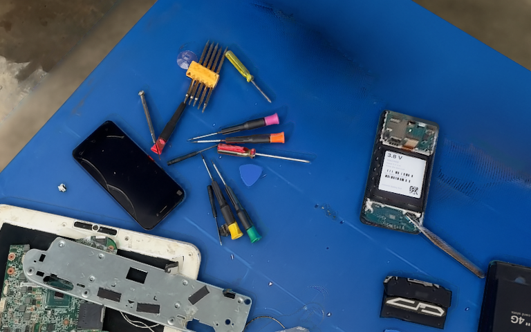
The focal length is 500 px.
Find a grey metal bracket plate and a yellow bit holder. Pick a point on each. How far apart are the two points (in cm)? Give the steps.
Grey metal bracket plate: pixel (82, 263), depth ≈ 59.2 cm
Yellow bit holder: pixel (198, 76), depth ≈ 68.2 cm
Offset in the image plane ≈ 26.8 cm
Depth offset = 68.2 − 59.2 = 9.0 cm
Straight-line distance = √(offset in the image plane² + depth offset²) = √(26.8² + 9.0²) = 28.3 cm
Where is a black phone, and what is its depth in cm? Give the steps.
Position in the image: (115, 157)
Edge pixels: (89, 134), (169, 214)
Size in the image = √((169 − 89)² + (214 − 134)²) = 113 px
Actual size ≈ 15.1 cm
Depth = focal length × actual size ÷ size in the image = 500 × 15.1 ÷ 113 = 66.8 cm
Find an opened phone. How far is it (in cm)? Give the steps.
Position in the image: (411, 164)
Edge pixels: (370, 166), (430, 178)
Size in the image = √((430 − 370)² + (178 − 166)²) = 61 px
Actual size ≈ 8.1 cm
Depth = focal length × actual size ÷ size in the image = 500 × 8.1 ÷ 61 = 66.4 cm
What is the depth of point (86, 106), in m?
0.679
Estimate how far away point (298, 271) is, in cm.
62.1
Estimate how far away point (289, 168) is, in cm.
66.2
